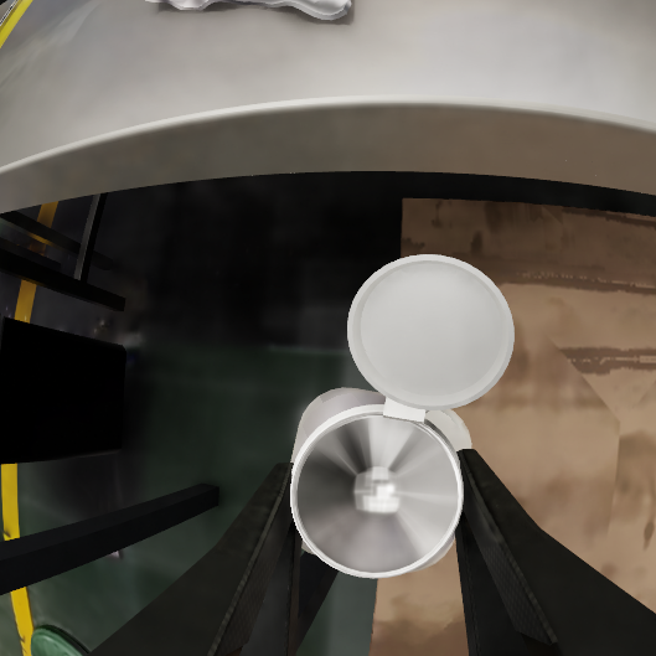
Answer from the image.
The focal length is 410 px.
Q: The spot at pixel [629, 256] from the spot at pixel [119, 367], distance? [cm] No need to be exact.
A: 95 cm
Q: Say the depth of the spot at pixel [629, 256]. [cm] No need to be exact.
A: 24 cm
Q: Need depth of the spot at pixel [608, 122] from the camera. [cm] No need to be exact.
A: 9 cm
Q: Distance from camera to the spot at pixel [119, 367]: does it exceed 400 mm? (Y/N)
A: Y
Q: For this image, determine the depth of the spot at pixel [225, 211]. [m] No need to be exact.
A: 0.91 m
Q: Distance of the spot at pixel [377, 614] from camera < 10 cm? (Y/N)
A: N
